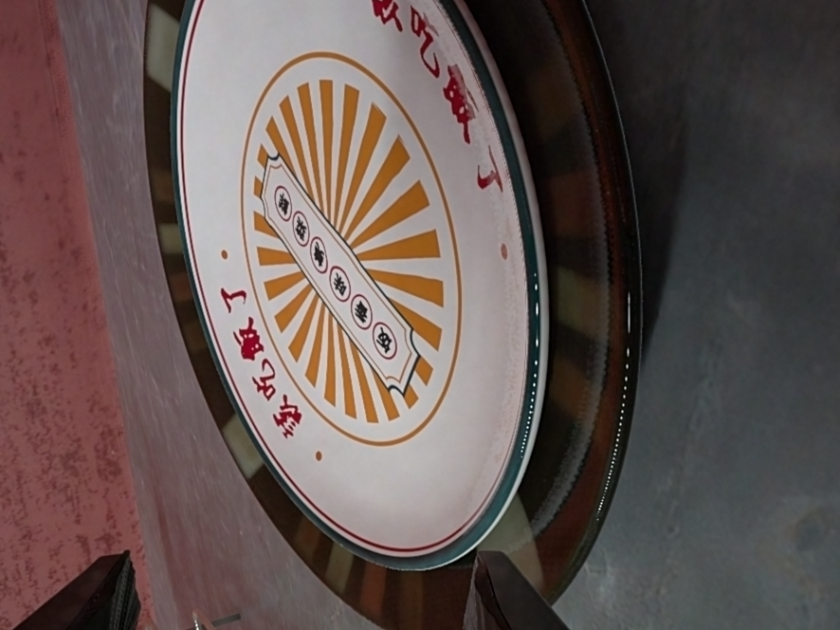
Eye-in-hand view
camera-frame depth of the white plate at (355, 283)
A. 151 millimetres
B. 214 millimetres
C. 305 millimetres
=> B
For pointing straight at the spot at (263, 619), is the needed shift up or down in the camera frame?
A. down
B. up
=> A
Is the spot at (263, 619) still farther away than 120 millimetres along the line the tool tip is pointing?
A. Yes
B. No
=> A
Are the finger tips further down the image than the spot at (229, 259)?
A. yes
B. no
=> A
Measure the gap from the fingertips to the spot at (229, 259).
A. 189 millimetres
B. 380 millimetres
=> A
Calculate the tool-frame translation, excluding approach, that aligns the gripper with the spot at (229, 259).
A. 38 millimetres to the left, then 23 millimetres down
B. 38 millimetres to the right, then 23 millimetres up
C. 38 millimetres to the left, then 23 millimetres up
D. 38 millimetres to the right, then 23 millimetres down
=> A
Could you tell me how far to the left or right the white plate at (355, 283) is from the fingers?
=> 7 millimetres to the right.
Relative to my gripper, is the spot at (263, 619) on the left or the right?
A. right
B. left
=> B
